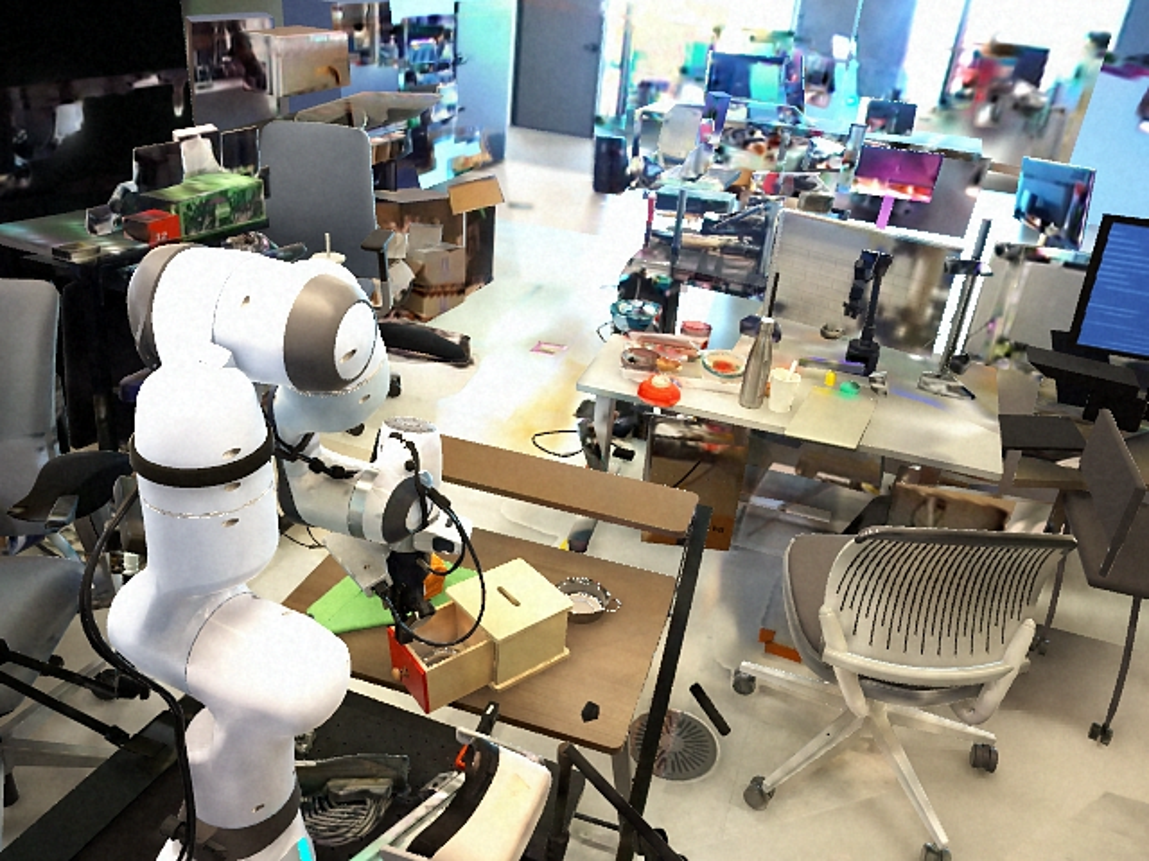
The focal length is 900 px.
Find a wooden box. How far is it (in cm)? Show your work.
Location: (516, 612)
Opposite edges: (521, 681), (529, 566)
Size in pixels = √((529 - 521)² + (681 - 566)²) = 115 px
Real size ≈ 18.8 cm
Depth = focal length · real size / size in pixels = 900 · 18.8 / 115 = 147.1 cm
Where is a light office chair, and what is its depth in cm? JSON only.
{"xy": [975, 621], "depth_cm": 184.6}
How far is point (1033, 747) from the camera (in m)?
2.35
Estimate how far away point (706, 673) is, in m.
2.49
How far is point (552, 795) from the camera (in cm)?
123.3
